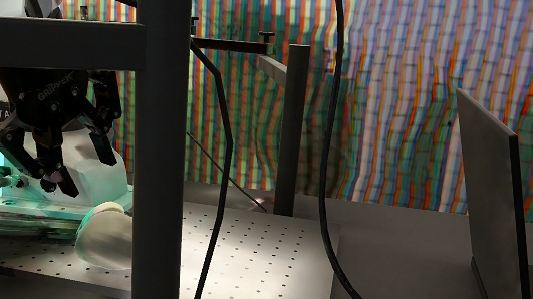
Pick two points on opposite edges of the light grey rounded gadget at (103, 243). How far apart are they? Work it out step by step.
Physical size ≈ 7.7 cm
Endpoints: (103, 202), (103, 267)
Size in the image = 267 − 202 = 65 px
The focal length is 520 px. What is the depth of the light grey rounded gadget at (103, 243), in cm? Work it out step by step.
Depth = focal length × physical size ÷ size in the image = 520 × 7.7 ÷ 65 = 61.6 cm
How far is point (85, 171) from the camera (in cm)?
68.6
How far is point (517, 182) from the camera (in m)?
0.369
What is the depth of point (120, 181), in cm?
73.9
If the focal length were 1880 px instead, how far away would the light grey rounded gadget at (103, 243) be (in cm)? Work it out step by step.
Depth = focal length × physical size ÷ size in the image = 1880 × 7.7 ÷ 65 = 222.7 cm
